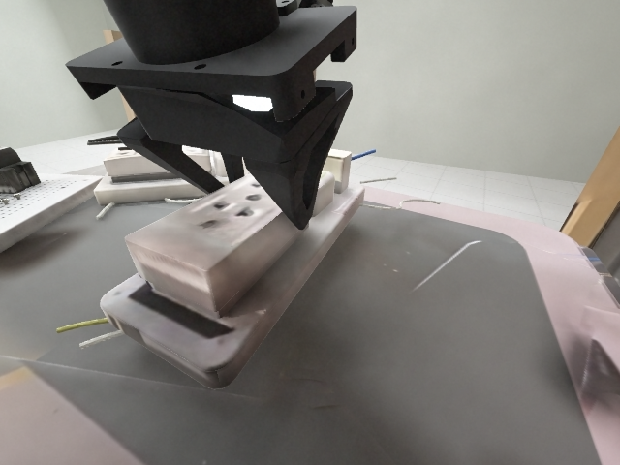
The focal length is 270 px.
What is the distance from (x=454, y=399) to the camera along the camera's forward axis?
0.13 m

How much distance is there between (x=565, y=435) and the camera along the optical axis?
122 millimetres

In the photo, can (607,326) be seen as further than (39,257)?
No

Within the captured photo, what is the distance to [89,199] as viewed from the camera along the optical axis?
0.29 m

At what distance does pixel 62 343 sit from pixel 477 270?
0.28 metres

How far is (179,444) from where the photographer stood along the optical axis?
0.11m

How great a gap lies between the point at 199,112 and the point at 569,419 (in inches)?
8.31

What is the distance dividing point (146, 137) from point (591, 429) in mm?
244

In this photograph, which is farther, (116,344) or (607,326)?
(607,326)

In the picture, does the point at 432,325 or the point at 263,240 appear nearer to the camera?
the point at 263,240

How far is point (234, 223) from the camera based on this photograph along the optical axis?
0.431 ft

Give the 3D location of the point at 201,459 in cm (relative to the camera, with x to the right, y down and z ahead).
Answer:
(-4.3, 9.1, 10.8)

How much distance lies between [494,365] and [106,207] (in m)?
0.35

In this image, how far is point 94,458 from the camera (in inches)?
4.18

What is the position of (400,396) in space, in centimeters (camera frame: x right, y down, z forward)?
(4.5, 8.1, 13.3)

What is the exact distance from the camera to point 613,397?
13.8 centimetres

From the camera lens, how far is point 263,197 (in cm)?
15.8
